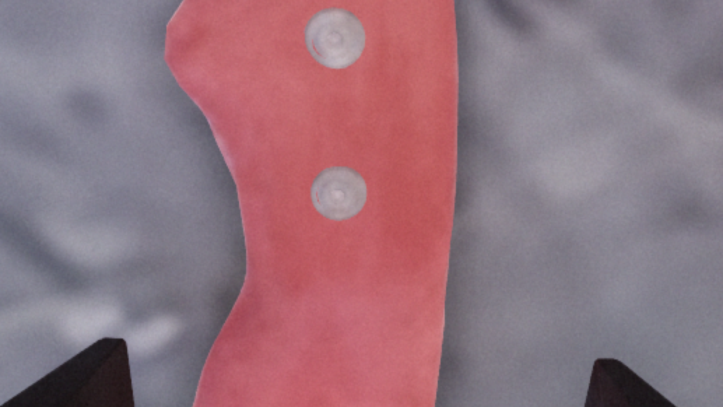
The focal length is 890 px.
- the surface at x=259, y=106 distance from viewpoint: 115 millimeters
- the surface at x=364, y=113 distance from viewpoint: 115 millimeters
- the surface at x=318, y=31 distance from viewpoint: 110 millimeters
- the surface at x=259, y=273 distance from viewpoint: 125 millimeters
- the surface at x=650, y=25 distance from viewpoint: 130 millimeters
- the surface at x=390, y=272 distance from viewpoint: 124 millimeters
